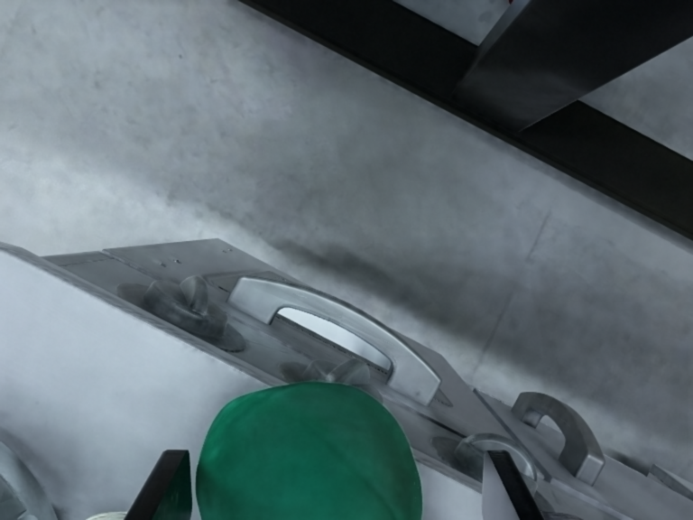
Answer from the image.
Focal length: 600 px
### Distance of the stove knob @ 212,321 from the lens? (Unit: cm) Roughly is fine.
24

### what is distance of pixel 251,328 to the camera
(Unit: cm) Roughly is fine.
30

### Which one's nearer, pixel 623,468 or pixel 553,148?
pixel 623,468

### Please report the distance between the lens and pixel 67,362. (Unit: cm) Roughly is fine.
21

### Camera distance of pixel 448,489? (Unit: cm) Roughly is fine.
21

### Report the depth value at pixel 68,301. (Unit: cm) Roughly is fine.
20

